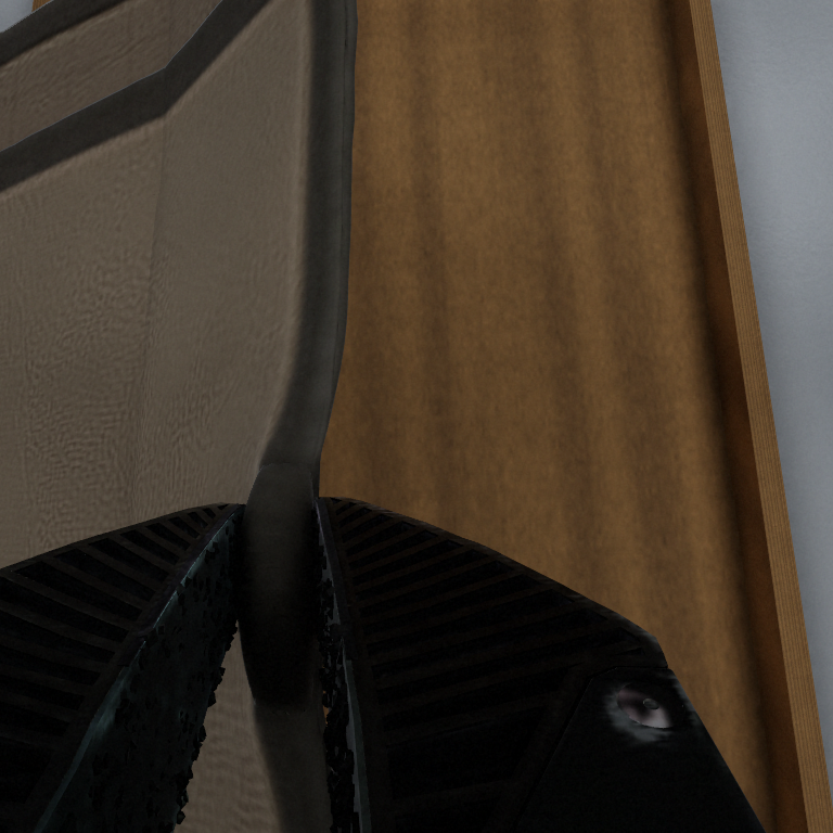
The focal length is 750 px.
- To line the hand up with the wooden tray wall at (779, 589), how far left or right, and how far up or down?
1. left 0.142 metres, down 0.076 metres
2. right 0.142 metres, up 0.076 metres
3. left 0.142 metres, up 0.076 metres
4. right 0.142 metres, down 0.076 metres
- 4
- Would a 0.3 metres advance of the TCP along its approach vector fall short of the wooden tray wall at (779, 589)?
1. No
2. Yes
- 1
